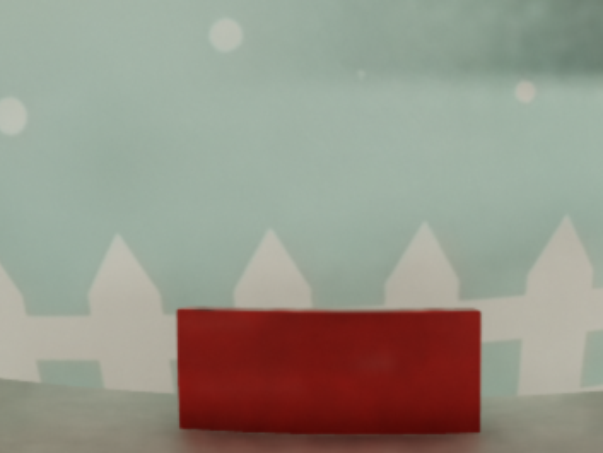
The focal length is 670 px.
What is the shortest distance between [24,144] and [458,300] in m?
0.184

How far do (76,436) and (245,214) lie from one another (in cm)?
17.0

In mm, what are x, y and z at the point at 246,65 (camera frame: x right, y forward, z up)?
(-20, 237, 58)

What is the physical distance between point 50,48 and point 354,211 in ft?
0.432

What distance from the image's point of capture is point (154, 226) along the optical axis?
25.4 centimetres

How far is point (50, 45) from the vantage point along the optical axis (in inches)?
9.15

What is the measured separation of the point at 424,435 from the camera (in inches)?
3.59

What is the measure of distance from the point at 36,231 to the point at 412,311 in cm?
20.2

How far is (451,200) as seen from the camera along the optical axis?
0.833ft

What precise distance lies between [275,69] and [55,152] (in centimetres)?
9.1

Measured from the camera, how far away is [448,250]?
10.24 inches

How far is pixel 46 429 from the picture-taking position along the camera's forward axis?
0.090 m

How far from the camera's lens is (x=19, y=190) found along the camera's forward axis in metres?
0.249

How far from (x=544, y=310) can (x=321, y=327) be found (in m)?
0.203

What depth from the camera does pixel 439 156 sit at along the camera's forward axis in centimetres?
24.9

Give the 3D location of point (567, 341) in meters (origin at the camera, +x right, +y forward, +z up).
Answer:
(0.116, 0.274, -0.052)

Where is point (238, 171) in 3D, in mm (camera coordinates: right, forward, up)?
(-24, 249, 20)

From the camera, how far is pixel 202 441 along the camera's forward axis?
8.9cm
